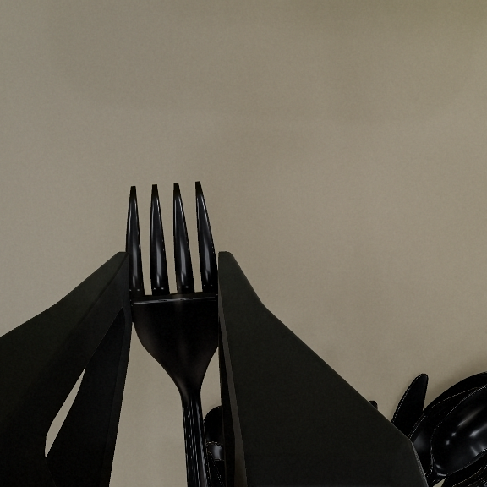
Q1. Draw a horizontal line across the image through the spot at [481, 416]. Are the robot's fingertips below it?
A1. no

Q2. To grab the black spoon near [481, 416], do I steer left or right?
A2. right

